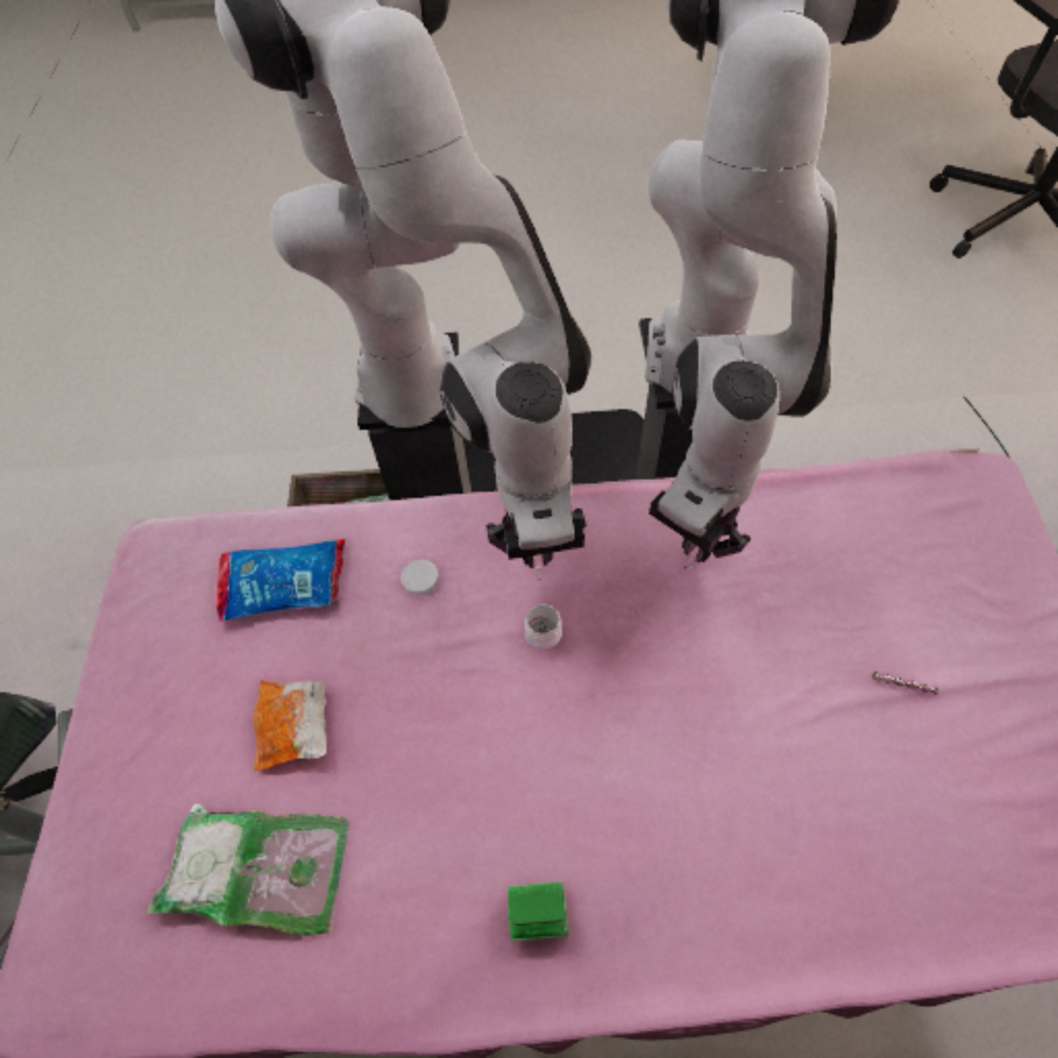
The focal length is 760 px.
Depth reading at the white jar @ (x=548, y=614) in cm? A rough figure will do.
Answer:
106
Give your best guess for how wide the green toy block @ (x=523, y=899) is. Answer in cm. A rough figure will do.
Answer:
6
